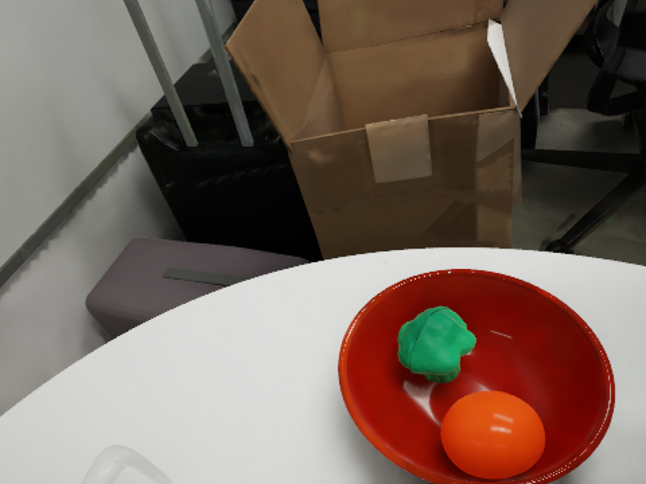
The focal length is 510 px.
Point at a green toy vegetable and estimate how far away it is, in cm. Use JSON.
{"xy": [435, 327], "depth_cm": 33.6}
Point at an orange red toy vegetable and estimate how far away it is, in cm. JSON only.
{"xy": [475, 429], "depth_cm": 28.9}
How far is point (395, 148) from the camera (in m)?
0.58
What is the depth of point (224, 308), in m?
0.48
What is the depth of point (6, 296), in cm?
93.1
